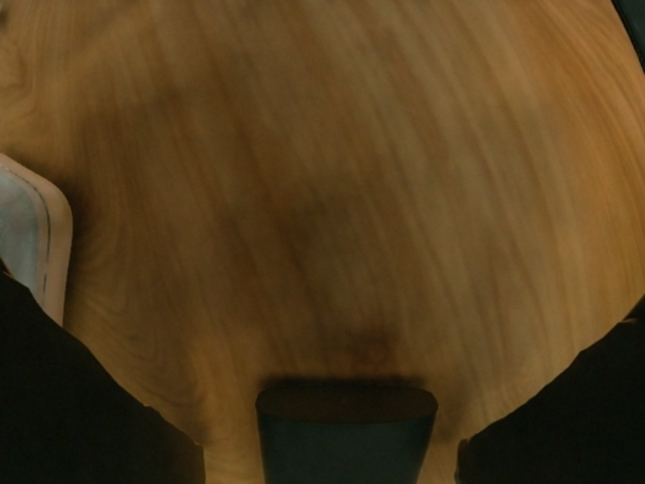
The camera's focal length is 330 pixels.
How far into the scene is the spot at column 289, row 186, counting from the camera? approx. 64 mm
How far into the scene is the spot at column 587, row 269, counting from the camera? approx. 67 mm
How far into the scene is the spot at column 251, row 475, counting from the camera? approx. 78 mm
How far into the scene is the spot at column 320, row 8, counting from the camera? approx. 57 mm
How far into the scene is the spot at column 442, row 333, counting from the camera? approx. 70 mm
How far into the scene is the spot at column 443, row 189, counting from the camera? approx. 64 mm
